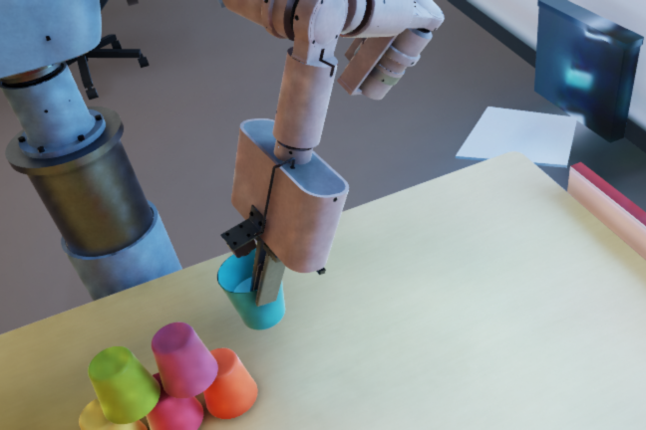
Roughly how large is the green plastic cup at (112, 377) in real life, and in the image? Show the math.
Physical size ≈ 10.0 cm
Edge pixels: (94, 357), (145, 414)
Size in pixels = sqrt((145 - 94)^2 + (414 - 357)^2) = 76 px
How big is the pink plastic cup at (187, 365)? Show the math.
Physical size ≈ 10.0 cm
Edge pixels: (174, 322), (196, 394)
Size in pixels = sqrt((196 - 174)^2 + (394 - 322)^2) = 75 px
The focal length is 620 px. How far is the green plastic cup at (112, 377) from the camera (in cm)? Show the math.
Depth = focal length * physical size / size in pixels = 620 * 10.0 / 76 = 81.6 cm
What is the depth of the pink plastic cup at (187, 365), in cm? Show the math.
Depth = focal length * physical size / size in pixels = 620 * 10.0 / 75 = 82.7 cm
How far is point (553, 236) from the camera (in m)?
1.09
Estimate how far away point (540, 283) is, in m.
1.02
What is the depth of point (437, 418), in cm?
85.1
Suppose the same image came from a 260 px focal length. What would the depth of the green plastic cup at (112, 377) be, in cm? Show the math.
Depth = focal length * physical size / size in pixels = 260 * 10.0 / 76 = 34.2 cm
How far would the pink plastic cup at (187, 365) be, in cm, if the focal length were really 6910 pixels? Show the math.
Depth = focal length * physical size / size in pixels = 6910 * 10.0 / 75 = 921.3 cm
